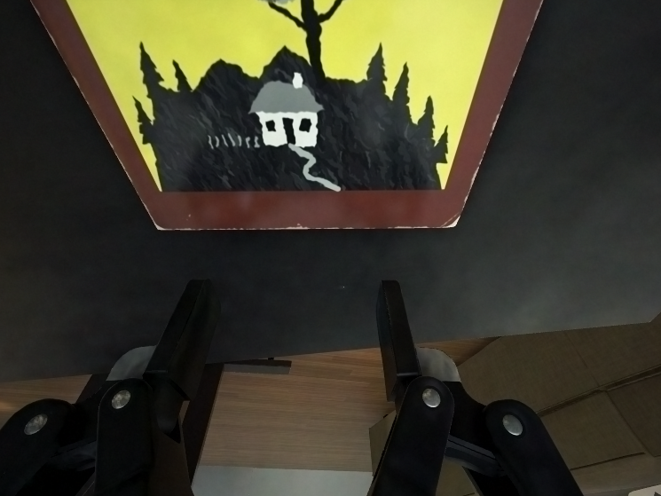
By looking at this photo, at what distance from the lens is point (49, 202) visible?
112 mm

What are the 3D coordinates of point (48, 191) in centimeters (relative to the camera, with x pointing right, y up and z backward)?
(-10.6, 2.1, -10.8)

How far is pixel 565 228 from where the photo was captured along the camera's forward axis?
12.1 cm

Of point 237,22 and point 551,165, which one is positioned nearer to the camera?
point 237,22

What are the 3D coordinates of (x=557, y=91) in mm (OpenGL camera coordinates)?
(68, 47, -85)

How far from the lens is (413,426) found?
2.68 inches

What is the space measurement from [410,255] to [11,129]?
0.497 feet

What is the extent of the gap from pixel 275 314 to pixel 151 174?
103 millimetres

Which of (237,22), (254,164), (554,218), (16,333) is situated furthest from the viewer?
(16,333)

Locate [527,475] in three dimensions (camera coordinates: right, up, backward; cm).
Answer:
(4.3, -4.9, -6.1)

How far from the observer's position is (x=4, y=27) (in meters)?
0.075

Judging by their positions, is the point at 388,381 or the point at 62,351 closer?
the point at 388,381

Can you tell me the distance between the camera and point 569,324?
174 millimetres

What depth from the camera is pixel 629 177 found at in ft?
0.344

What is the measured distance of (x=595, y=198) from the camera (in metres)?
0.111

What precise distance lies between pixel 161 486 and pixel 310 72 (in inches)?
3.93

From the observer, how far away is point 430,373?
0.082m

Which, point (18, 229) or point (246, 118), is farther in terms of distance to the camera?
point (18, 229)

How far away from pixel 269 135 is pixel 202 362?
8.1cm

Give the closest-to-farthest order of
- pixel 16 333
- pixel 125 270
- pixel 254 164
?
pixel 254 164
pixel 125 270
pixel 16 333

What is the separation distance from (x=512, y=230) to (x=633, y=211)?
0.046 metres

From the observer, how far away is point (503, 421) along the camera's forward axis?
69 mm

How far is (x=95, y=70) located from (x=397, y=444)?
0.367ft
